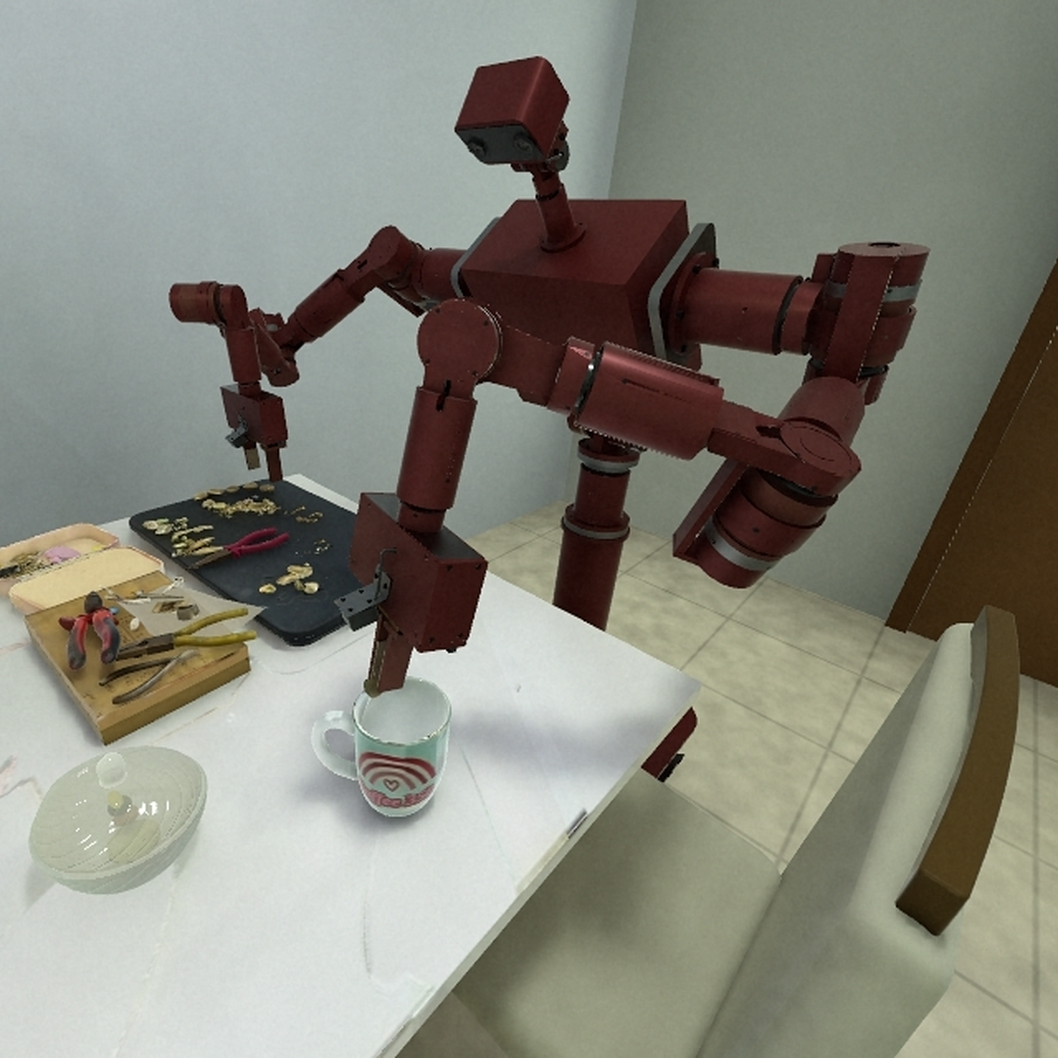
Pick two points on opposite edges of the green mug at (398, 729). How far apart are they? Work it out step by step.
Physical span ~ 11.2 cm
Opposite edges: (355, 780), (436, 686)
Span in the image = sqrt((436 - 355)**2 + (780 - 686)**2) = 124 px
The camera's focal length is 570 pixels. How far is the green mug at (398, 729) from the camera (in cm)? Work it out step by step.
Depth = focal length * physical span / span in the image = 570 * 11.2 / 124 = 51.5 cm
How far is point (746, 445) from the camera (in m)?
0.418
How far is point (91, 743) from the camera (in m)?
0.572
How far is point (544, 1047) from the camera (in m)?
0.596
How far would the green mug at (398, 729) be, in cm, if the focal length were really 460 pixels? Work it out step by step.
Depth = focal length * physical span / span in the image = 460 * 11.2 / 124 = 41.5 cm
